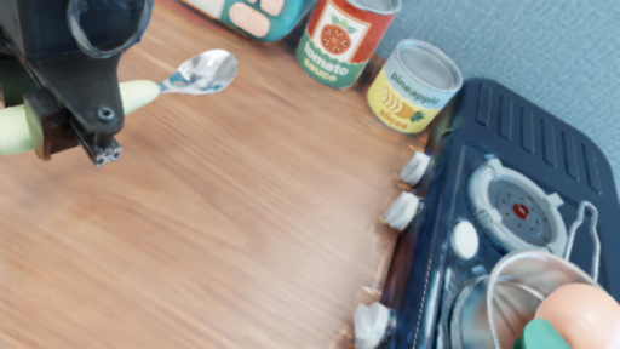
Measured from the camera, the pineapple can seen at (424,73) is 36 centimeters away.
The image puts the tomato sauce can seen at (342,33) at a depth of 34 centimeters.
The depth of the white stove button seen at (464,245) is 26 centimeters.
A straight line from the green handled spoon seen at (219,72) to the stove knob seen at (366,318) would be 18 centimeters long.
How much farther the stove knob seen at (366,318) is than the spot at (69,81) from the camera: 8 centimeters.
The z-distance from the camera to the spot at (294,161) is 31 centimeters.
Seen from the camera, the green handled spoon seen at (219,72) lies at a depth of 27 centimeters.
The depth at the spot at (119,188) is 25 centimeters.
